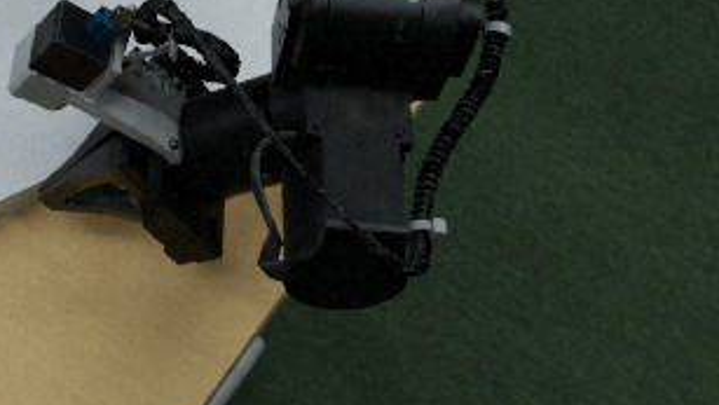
**Question:** Between pixel x=282, y=364 and pixel x=71, y=52, which is nearer the lens? Use a full sentence.
**Answer:** The nearer to the camera, of pixel x=71, y=52 and pixel x=282, y=364, is pixel x=71, y=52.

**Question:** Between pixel x=104, y=345 and pixel x=596, y=239, which is nearer the lens? Use a full sentence.
**Answer:** The nearer to the camera, of pixel x=596, y=239 and pixel x=104, y=345, is pixel x=104, y=345.

**Question:** Between pixel x=523, y=59 and pixel x=300, y=333, which is nearer the lens? Use a full sentence.
**Answer:** The nearer to the camera, of pixel x=300, y=333 and pixel x=523, y=59, is pixel x=300, y=333.

**Question:** What's the range from the camera to pixel x=563, y=183? [m] Use a full sentence.
**Answer:** The distance between the lens and pixel x=563, y=183 is 1.50 m.

**Question:** Estimate the true distance between pixel x=71, y=52 and pixel x=596, y=239. [m] Use a full sentence.
**Answer:** As the crow flies, pixel x=71, y=52 to pixel x=596, y=239 is 1.10 m.

